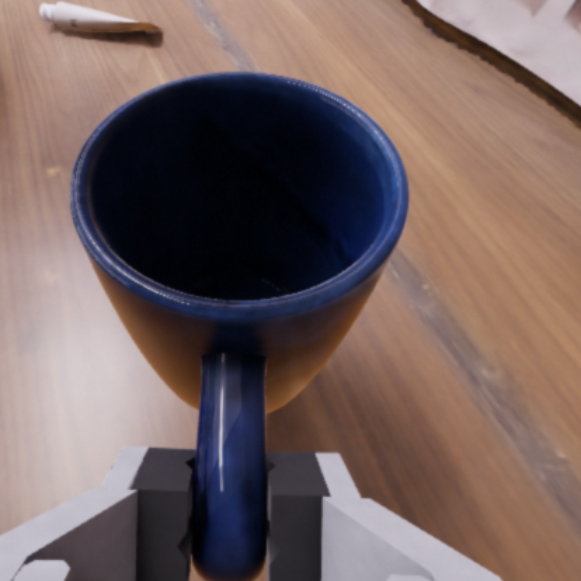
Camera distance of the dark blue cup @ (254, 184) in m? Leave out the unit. 0.150
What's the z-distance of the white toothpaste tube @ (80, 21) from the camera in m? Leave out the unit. 0.349
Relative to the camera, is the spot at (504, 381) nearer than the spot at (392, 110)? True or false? true
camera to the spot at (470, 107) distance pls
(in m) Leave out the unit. 0.360
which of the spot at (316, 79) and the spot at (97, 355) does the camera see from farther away spot at (316, 79)
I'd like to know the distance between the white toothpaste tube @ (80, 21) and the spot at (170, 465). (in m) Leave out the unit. 0.443
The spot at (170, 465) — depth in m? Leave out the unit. 0.076
